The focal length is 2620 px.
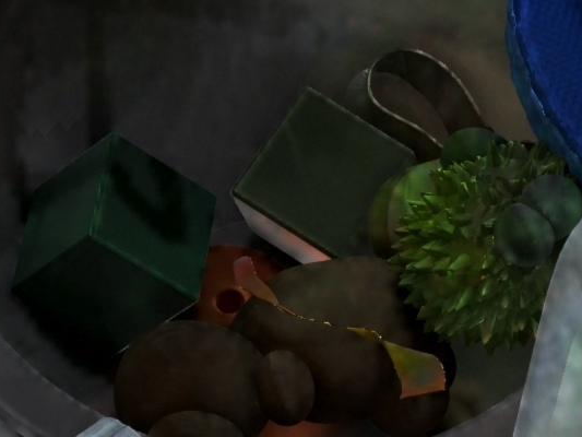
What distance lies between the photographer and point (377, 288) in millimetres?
533

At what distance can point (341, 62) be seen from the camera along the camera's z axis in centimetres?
59.5

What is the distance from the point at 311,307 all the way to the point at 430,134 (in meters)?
0.075

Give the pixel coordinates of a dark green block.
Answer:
(97, 249)

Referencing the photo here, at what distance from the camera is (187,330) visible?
1.746 ft

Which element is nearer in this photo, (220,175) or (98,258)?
(98,258)

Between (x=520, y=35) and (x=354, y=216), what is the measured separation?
57 mm

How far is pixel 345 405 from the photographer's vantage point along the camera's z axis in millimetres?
533

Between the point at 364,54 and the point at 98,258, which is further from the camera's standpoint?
the point at 364,54

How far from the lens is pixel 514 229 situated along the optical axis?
0.501 meters

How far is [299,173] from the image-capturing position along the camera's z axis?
1.852 ft

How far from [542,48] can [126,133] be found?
0.352 ft

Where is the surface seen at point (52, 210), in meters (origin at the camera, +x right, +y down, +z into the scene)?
(-0.051, -0.002, 0.557)

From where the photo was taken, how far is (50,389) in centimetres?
49.5

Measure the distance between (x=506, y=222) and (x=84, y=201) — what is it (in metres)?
0.094

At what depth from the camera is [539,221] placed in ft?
1.641

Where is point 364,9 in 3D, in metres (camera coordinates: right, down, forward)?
(0.016, -0.047, 0.590)
